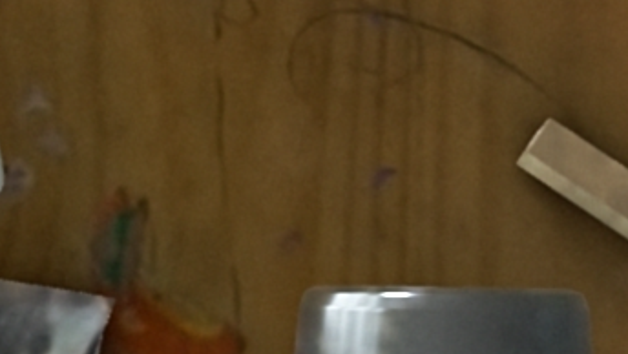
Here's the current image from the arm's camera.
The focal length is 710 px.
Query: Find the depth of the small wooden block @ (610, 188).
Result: About 215 mm.
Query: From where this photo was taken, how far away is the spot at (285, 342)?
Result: About 248 mm.
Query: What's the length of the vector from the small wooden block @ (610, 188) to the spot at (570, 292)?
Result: About 91 mm.
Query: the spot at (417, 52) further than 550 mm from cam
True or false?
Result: False.
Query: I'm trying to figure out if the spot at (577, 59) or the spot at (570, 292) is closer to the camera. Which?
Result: The spot at (570, 292).
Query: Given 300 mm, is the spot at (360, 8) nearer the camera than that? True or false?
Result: True.
